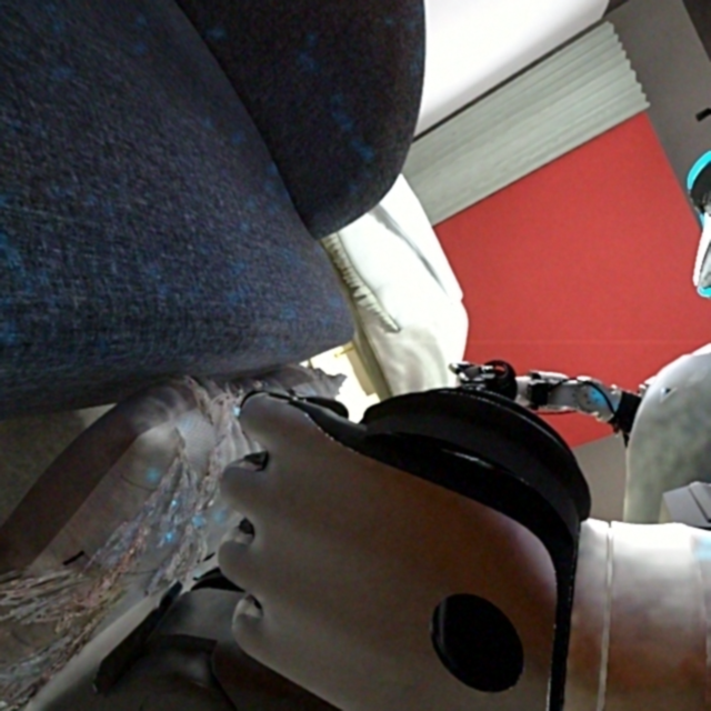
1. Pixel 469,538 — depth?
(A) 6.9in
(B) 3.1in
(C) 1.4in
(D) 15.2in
B
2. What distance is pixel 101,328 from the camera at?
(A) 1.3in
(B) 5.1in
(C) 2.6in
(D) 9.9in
D
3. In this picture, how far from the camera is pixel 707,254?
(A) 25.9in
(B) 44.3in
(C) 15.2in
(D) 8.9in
C
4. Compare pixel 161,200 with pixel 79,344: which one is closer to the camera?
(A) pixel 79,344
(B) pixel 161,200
A
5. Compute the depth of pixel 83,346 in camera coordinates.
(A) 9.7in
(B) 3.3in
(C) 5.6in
A
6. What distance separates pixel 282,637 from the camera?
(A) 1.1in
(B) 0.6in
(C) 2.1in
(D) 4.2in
D
